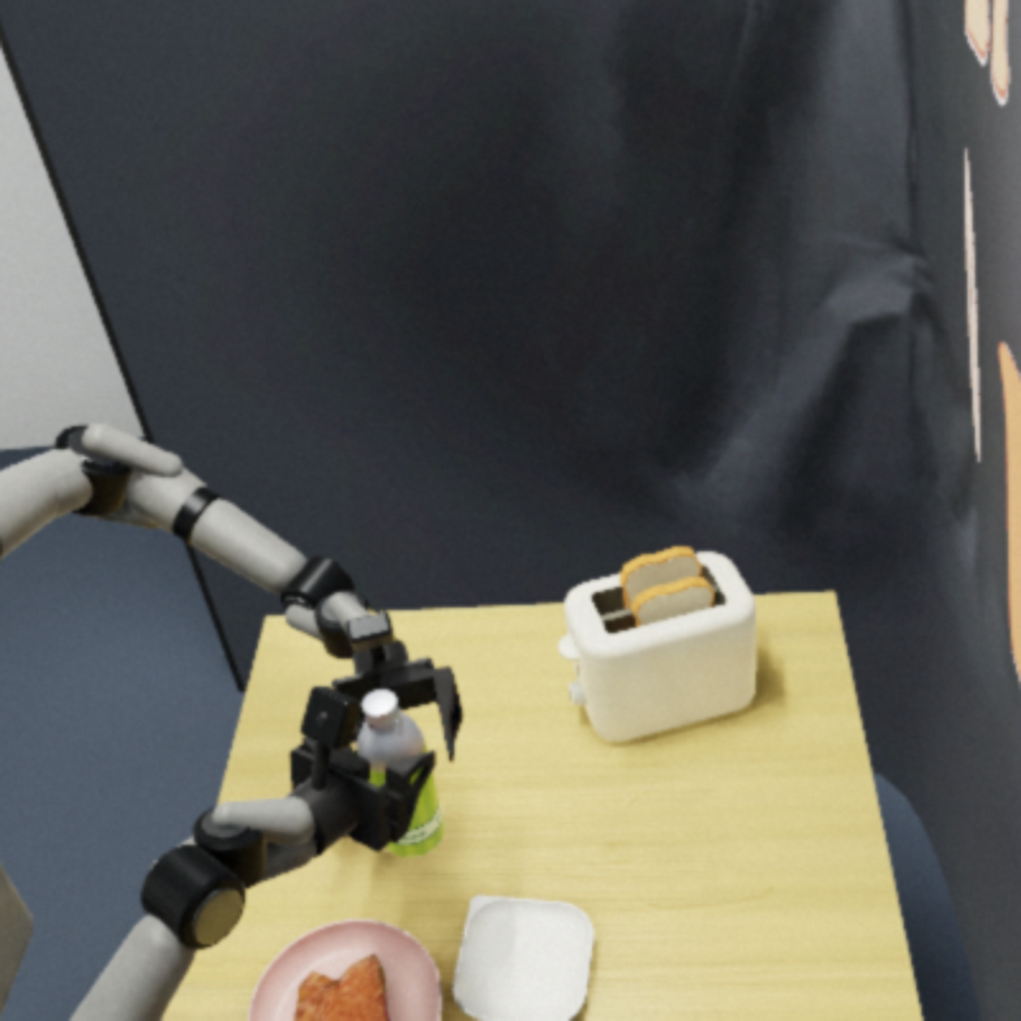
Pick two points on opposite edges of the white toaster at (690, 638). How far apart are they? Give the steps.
True size ≈ 21.3 cm
Opposite edges: (574, 669), (755, 622)
Size in the image = √((755 − 574)² + (669 − 622)²) = 187 px
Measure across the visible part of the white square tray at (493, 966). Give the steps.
True size ≈ 13.5 cm
Opposite edges: (459, 955), (589, 967)
Size in the image = √((589 − 459)² + (967 − 955)²) = 131 px
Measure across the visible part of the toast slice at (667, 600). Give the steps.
True size ≈ 9.3 cm
Opposite edges: (633, 610), (711, 589)
Size in the image = √((711 − 633)² + (610 − 589)²) = 81 px
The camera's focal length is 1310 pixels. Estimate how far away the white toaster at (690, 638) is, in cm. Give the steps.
Depth = focal length × true size ÷ size in the image = 1310 × 21.3 ÷ 187 = 149.2 cm
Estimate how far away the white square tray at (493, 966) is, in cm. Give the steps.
Depth = focal length × true size ÷ size in the image = 1310 × 13.5 ÷ 131 = 135.0 cm
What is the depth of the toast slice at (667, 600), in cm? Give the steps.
Depth = focal length × true size ÷ size in the image = 1310 × 9.3 ÷ 81 = 150.4 cm
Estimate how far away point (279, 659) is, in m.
1.777
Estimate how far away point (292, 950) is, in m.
1.385
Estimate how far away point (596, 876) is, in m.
1.425
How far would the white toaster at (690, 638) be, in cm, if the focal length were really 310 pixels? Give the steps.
Depth = focal length × true size ÷ size in the image = 310 × 21.3 ÷ 187 = 35.3 cm
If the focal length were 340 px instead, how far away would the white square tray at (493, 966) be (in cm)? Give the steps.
Depth = focal length × true size ÷ size in the image = 340 × 13.5 ÷ 131 = 35.0 cm
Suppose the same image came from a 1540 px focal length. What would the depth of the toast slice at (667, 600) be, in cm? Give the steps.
Depth = focal length × true size ÷ size in the image = 1540 × 9.3 ÷ 81 = 176.8 cm
